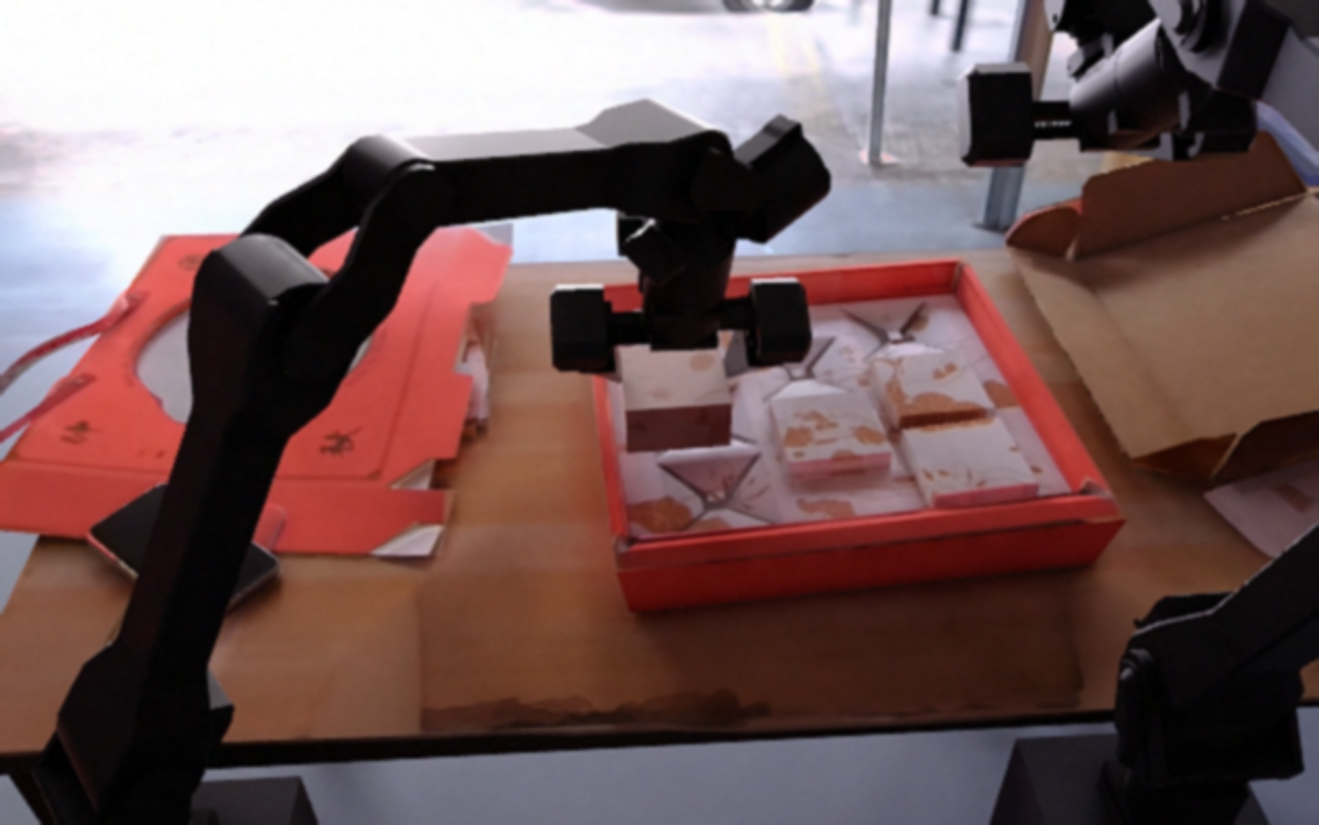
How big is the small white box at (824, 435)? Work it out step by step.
True span ≈ 8.7 cm
Opposite edges: (777, 441), (881, 429)
Apparent span = √((881 - 777)² + (441 - 429)²) = 105 px
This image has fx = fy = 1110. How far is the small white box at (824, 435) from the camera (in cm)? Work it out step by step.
Distance from the camera = focal length × true span / apparent span = 1110 × 8.7 / 105 = 92.0 cm
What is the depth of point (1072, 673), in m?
0.791
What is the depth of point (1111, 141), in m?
0.686
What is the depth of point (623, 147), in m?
0.613
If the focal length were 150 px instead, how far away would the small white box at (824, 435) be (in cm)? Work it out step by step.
Distance from the camera = focal length × true span / apparent span = 150 × 8.7 / 105 = 12.4 cm
